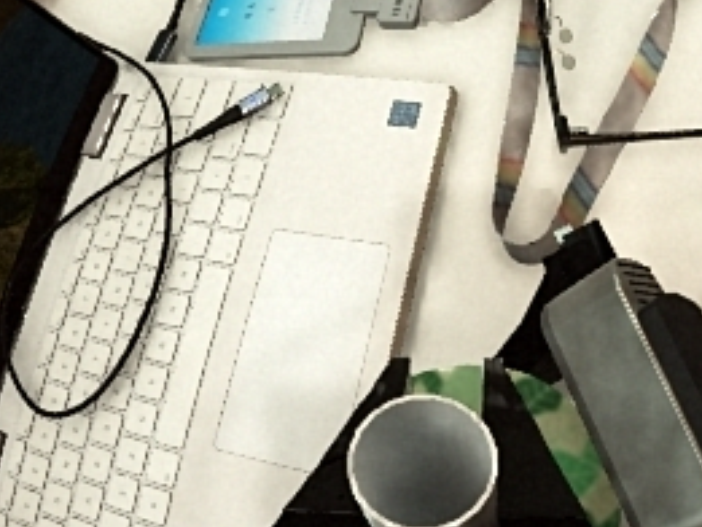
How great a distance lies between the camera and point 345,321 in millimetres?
360

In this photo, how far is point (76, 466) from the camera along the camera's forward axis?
36.7 centimetres

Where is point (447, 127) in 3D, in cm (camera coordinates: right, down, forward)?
(4.8, -6.8, 38.6)

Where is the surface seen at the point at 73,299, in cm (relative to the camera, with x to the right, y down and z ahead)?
(-14.8, 2.1, 40.3)

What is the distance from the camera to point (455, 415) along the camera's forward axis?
6.2 centimetres

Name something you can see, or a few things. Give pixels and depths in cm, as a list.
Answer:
- white tube (450, 498): 8.4 cm

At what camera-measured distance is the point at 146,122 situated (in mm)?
434

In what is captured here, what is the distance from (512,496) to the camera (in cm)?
7.2

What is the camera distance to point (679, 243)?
336 mm

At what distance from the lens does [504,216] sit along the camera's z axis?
36.3 cm

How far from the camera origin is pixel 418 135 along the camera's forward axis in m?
0.386

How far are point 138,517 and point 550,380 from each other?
0.657ft
